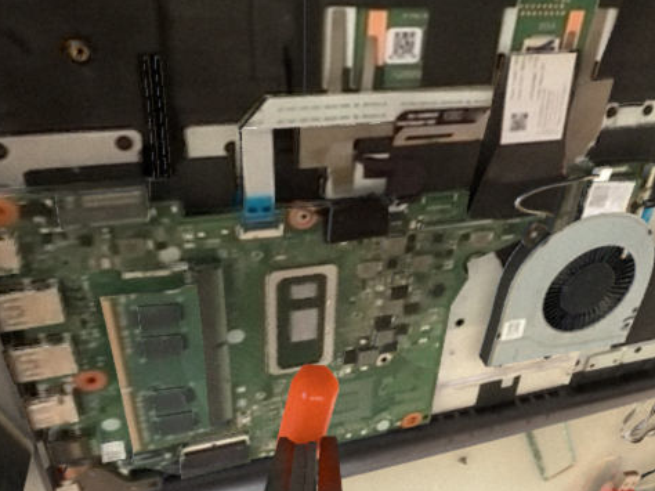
Prompt: Compute the depth of the grey laptop cooling fan near [579, 311] in camera coordinates. Don't use digits.
Response: Nine inches

Prompt: Which of the two, the orange handled screwdriver near [319, 385] or the green ram stick near [147, 385], is further from the camera?
Response: The green ram stick

Prompt: What's the 3D distance the grey laptop cooling fan near [579, 311] to the green ram stick near [147, 385]? Don't use digits.
Response: Seven inches

Prompt: Find the distance between the spot at pixel [71, 472] and the camera. Don't use digits.
Response: Seven inches

Prompt: Estimate the real-world distance between the orange handled screwdriver near [319, 385] and the spot at pixel [505, 325]. Don't use digits.
Response: Four inches

Prompt: the spot at pixel [505, 325] or the spot at pixel [420, 109] nearer to camera
Response: The spot at pixel [420, 109]

Prompt: What's the range from the camera to the spot at pixel [532, 33]? Don't use digits.
Response: Six inches

Prompt: How distant is the spot at pixel [422, 7] from the spot at pixel [71, 472]? Don't use digits.
Response: Eight inches

